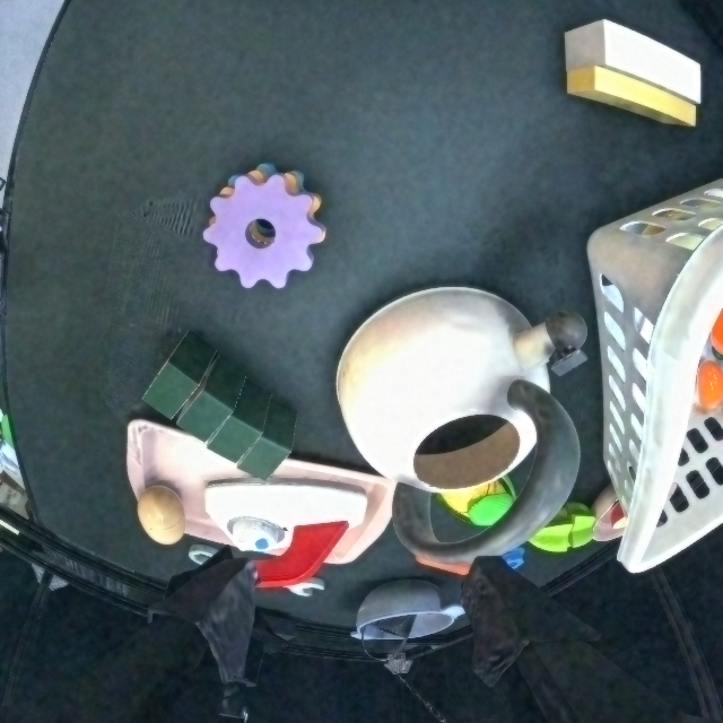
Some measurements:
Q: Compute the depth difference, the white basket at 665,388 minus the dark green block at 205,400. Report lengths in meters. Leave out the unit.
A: -0.083
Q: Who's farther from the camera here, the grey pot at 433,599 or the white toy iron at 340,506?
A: grey pot
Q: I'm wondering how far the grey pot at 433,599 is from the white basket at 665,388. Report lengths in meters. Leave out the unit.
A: 0.361
